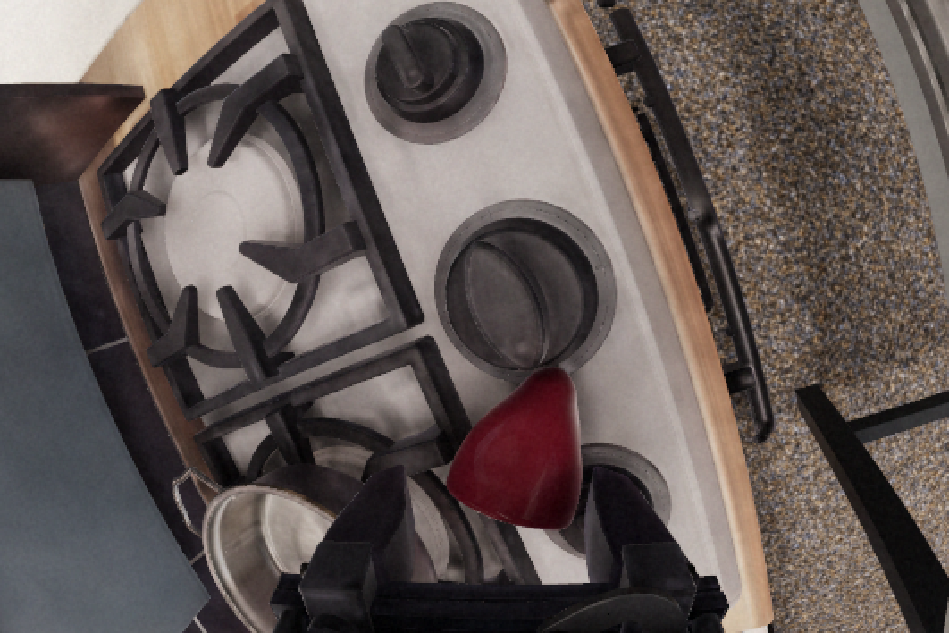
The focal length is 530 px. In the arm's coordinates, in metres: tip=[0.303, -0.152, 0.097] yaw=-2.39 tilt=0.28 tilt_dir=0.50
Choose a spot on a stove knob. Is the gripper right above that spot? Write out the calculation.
Stove knob: at (517, 292)
Spot straight below the gripper: (530, 438)
Error right in the image ≈ 0.000 m
Error up in the image ≈ 0.053 m
Image right, in the arm's axes = (cos(yaw), sin(yaw)) = (cos(-2.39), sin(-2.39)) = (-0.731, -0.683)
Image up, in the arm's axes = (-sin(yaw), cos(yaw)) = (0.683, -0.731)
Move = error right · image right + error up · image up = 0.000 · (-0.731, -0.683) + 0.053 · (0.683, -0.731) = (0.036, -0.039) m
New position = tip + move = (0.303, -0.152) + (0.036, -0.039) = (0.339, -0.191) m
Length of the move = √(0.036² + (-0.039)²) = 0.053 m
Lined up (within 0.02 m)? 0.053 ≥ 0.02, so no
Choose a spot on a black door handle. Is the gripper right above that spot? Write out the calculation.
Black door handle: at (730, 292)
Spot straight below the gripper: (530, 438)
Error right in the image ≈ 0.070 m
Error up in the image ≈ 0.044 m
Image right, in the arm's axes = (cos(yaw), sin(yaw)) = (cos(-2.39), sin(-2.39)) = (-0.731, -0.683)
Image up, in the arm's axes = (-sin(yaw), cos(yaw)) = (0.683, -0.731)
Move = error right · image right + error up · image up = 0.070 · (-0.731, -0.683) + 0.044 · (0.683, -0.731) = (-0.021, -0.080) m
New position = tip + move = (0.303, -0.152) + (-0.021, -0.080) = (0.282, -0.232) m
Length of the move = √((-0.021)² + (-0.080)²) = 0.083 m
Lined up (within 0.02 m)? 0.083 ≥ 0.02, so no
